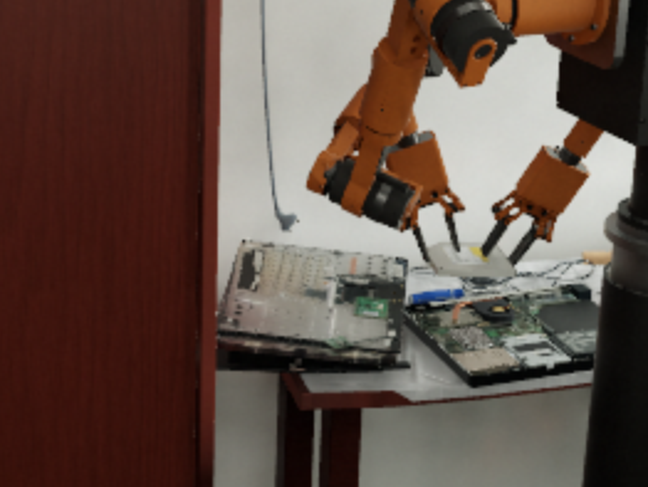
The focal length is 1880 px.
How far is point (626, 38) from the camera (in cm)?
235.5
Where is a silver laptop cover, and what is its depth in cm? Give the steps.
Position in the image: (270, 292)
Edge pixels: (227, 286), (405, 306)
Span in the image = sqrt((405 - 227)**2 + (306 - 286)**2) = 179 px
Actual span ~ 27.3 cm
Distance from the camera = focal length * actual span / span in the image = 1880 * 27.3 / 179 = 286.7 cm
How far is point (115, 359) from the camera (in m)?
2.569
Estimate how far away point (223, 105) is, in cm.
301.2
